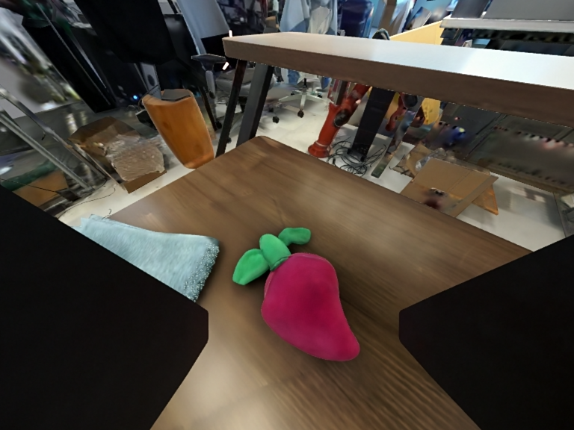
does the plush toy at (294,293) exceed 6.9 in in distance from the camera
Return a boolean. false
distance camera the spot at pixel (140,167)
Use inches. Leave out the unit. 48.2
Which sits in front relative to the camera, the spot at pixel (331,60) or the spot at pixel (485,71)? spot at pixel (485,71)
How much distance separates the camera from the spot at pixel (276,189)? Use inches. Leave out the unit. 9.0
